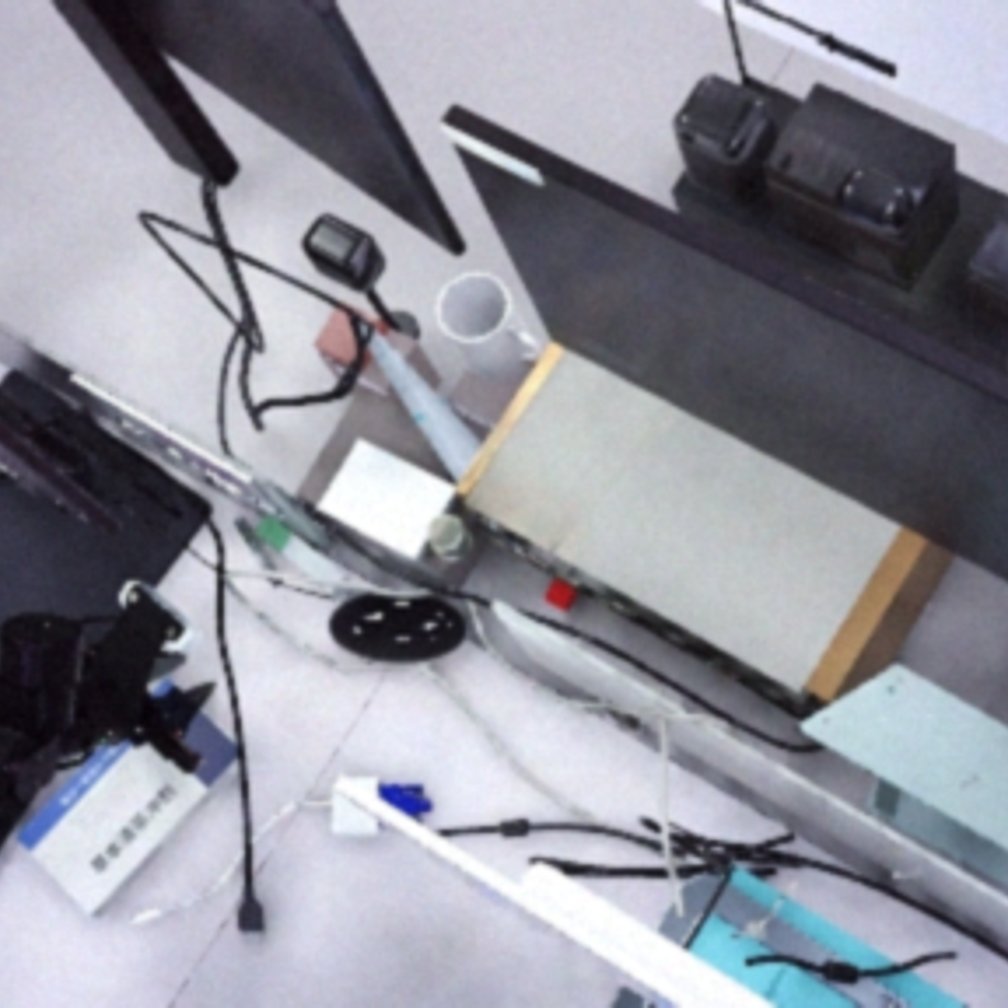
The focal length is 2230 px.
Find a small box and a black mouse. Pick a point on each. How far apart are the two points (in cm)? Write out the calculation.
Small box: at (355, 495), depth ~ 183.9 cm
Black mouse: at (383, 642), depth ~ 182.4 cm
Offset in the image plane ~ 12.3 cm
Depth offset = 183.9 - 182.4 = 1.5 cm
Straight-line distance = sqrt(offset in the image plane**2 + depth offset**2) = sqrt(12.3**2 + 1.5**2) = 12.4 cm
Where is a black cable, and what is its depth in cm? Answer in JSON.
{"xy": [250, 929], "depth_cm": 179.7}
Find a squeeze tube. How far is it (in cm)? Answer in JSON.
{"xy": [446, 432], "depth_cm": 181.4}
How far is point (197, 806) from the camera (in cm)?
183.8
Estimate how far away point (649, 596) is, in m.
1.687
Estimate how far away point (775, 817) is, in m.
1.749
